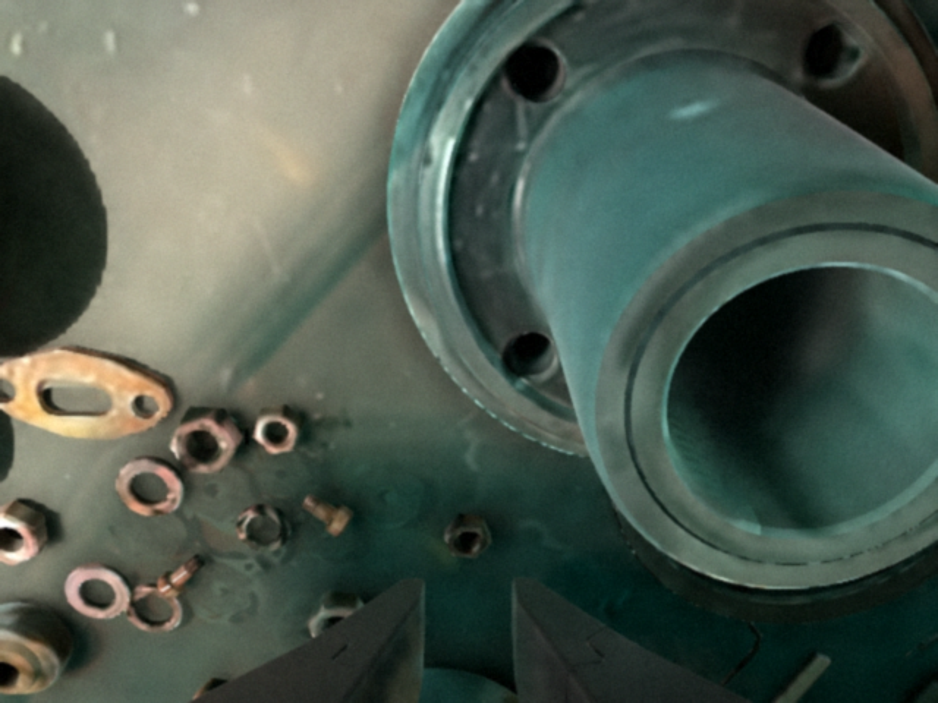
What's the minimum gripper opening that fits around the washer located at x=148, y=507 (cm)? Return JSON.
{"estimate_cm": 1.4}
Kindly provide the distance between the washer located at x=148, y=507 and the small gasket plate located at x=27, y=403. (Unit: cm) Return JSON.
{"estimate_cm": 3.2}
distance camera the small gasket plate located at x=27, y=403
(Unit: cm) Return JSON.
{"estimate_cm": 18.2}
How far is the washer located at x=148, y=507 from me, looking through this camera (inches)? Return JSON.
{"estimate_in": 7.6}
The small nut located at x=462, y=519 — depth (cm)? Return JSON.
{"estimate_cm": 19.3}
